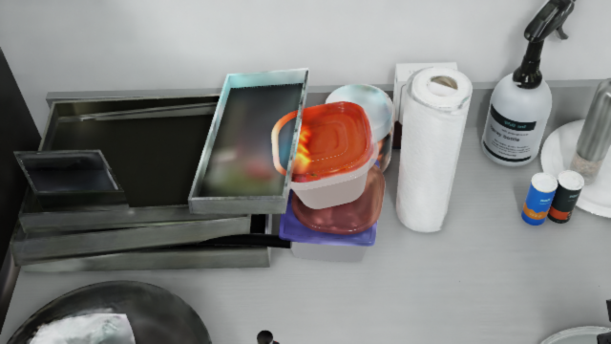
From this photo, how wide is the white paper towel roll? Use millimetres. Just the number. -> 89
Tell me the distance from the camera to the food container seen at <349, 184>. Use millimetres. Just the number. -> 1069
